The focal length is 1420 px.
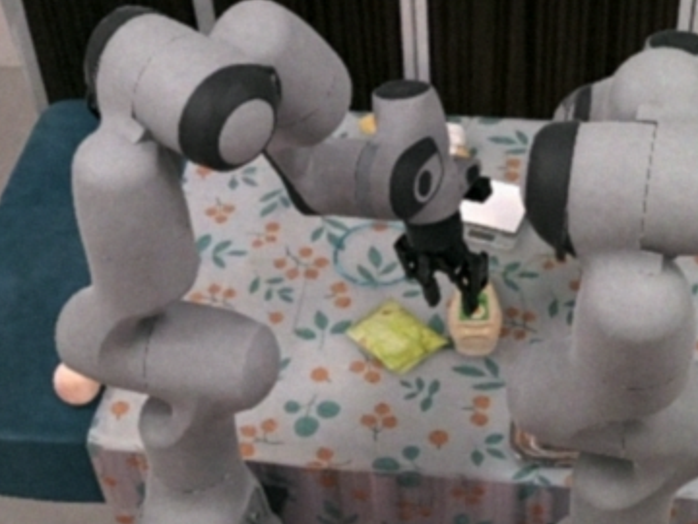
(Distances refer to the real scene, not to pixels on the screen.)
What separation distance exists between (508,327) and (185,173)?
60.7cm

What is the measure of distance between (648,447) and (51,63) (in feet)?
4.866

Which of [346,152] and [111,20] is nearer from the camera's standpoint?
[111,20]

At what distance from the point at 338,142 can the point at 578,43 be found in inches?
38.53

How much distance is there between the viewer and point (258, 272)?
2.104 m

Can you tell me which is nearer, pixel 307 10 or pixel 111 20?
pixel 111 20

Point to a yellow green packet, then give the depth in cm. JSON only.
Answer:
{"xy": [382, 338], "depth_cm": 197.6}

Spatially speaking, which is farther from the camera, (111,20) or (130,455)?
(130,455)

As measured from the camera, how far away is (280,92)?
136.6 centimetres

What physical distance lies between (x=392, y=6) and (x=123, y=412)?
105.7cm

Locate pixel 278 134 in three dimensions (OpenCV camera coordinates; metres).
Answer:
(-0.074, -0.133, 1.484)

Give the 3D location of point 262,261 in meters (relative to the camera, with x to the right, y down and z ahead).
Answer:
(-0.129, -0.002, 2.120)

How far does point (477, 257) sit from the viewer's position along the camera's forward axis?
181.2 centimetres

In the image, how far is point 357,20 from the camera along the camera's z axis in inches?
106.90

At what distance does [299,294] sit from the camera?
2.068 metres

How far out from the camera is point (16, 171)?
2305 mm

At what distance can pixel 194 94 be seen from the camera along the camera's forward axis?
1288mm

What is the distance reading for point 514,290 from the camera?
2042mm
